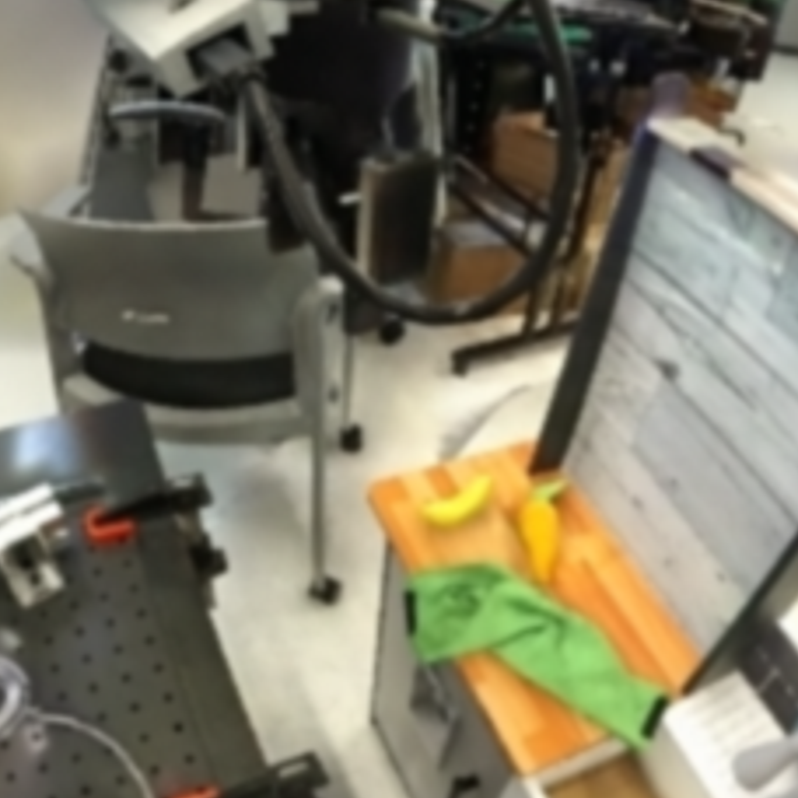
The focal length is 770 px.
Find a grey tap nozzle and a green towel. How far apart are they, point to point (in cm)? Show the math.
Grey tap nozzle: at (775, 757), depth ≈ 52.3 cm
Green towel: at (593, 687), depth ≈ 72.5 cm
Difference in the image plane ≈ 10.7 cm
Depth difference = 72.5 - 52.3 = 20.2 cm
Straight-line distance = sqrt(difference in the image plane^2 + depth difference^2) = sqrt(10.7^2 + 20.2^2) = 22.9 cm
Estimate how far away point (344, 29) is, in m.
0.27
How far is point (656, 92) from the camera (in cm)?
62.3
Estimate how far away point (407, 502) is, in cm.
90.2
